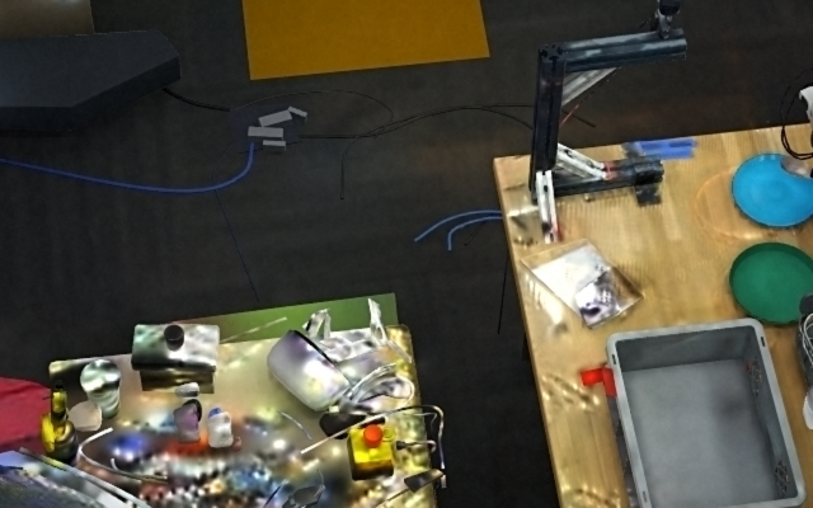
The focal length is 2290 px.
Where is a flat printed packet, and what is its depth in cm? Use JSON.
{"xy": [598, 295], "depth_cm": 444.5}
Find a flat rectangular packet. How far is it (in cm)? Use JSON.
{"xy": [563, 271], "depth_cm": 449.1}
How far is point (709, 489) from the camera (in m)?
4.244
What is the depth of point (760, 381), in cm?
436.0
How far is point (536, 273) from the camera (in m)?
4.487
